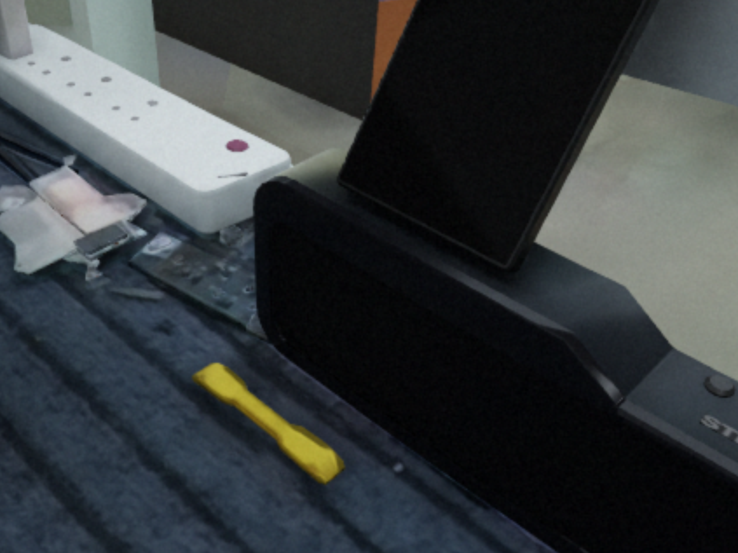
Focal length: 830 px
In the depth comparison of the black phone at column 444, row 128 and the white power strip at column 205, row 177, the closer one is the black phone.
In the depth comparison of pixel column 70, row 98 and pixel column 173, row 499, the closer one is pixel column 173, row 499.
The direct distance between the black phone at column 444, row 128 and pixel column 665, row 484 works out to 134 mm.
